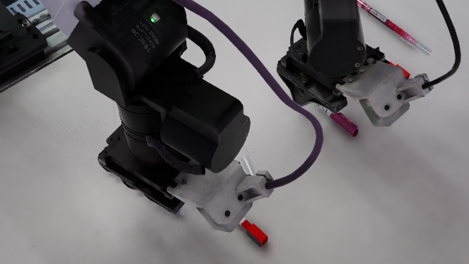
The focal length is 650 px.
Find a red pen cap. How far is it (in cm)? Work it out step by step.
Location: (255, 231)
Opposite edges: (243, 221), (265, 243)
Size in the image = √((265 − 243)² + (243 − 221)²) = 31 px
Actual size ≈ 3.6 cm
Depth = focal length × actual size / size in the image = 650 × 3.6 / 31 = 75.5 cm
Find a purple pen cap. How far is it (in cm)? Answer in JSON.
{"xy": [340, 121], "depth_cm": 83.6}
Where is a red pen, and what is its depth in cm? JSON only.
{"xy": [407, 37], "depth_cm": 92.4}
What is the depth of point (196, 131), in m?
0.54
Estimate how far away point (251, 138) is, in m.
0.83
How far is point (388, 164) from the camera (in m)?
0.81
